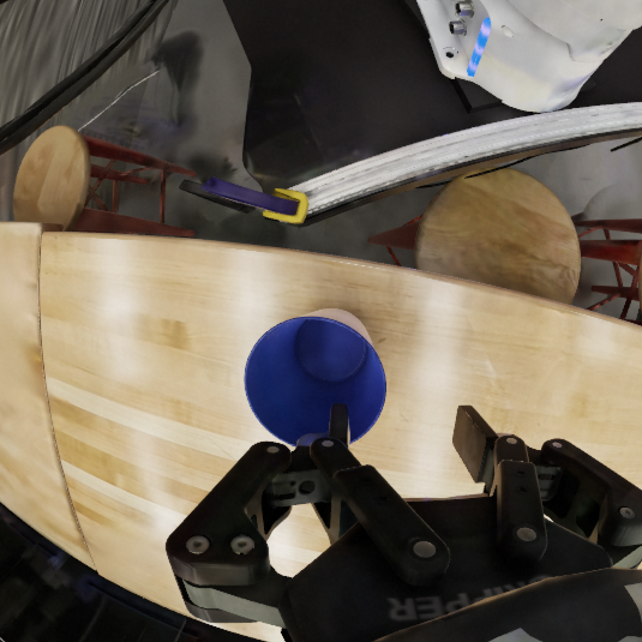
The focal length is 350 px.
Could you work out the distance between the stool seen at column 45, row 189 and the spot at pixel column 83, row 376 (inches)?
approx 26.4in
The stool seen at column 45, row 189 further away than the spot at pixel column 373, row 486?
Yes.
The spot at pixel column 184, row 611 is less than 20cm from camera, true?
No.
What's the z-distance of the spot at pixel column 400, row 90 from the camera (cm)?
Estimated at 26.8cm.
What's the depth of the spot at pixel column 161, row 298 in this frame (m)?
0.295m or so.
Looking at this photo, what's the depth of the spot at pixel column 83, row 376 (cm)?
I'd say 32.8cm.
